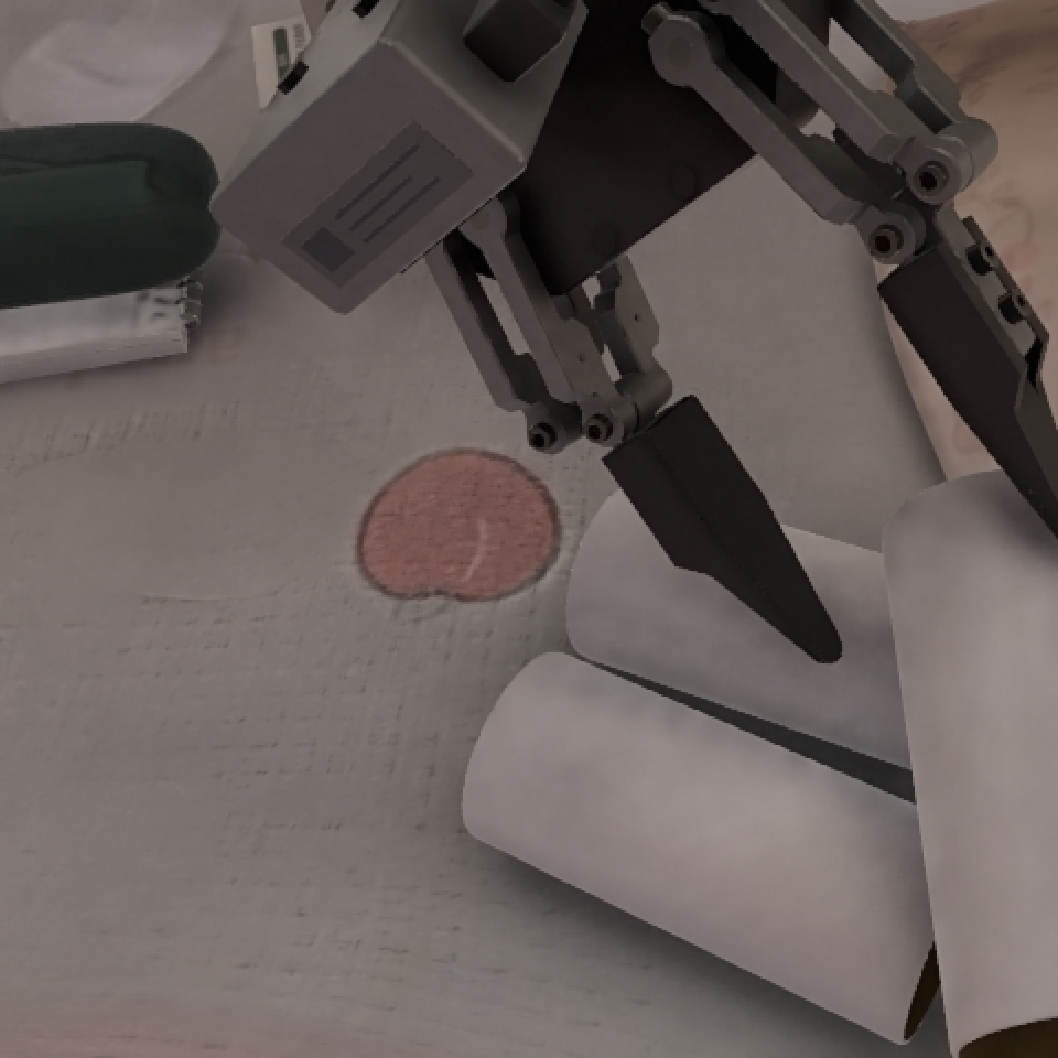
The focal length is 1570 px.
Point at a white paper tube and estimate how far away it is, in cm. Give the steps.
Position in the image: (787, 878)
Opposite edges: (673, 934), (767, 740)
Span in the image = √((767 - 673)² + (934 - 740)²) = 216 px
Physical span ≈ 4.3 cm
Depth = focal length · physical span / span in the image = 1570 · 4.3 / 216 = 31.3 cm
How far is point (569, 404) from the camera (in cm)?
30.9
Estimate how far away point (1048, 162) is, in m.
0.437
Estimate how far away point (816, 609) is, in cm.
31.5
